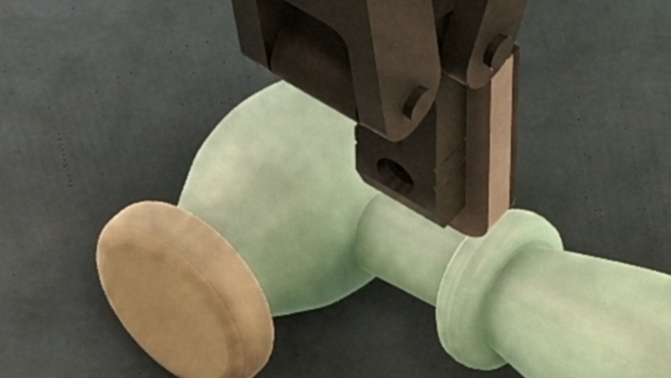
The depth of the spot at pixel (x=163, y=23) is 84.2 cm.
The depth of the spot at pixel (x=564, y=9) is 83.9 cm.
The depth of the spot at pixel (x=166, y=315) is 77.1 cm.
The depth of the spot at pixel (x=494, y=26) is 63.4 cm.
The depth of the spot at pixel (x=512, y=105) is 65.5 cm.
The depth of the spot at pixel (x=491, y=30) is 63.3 cm.
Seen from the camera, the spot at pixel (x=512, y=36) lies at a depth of 64.0 cm.
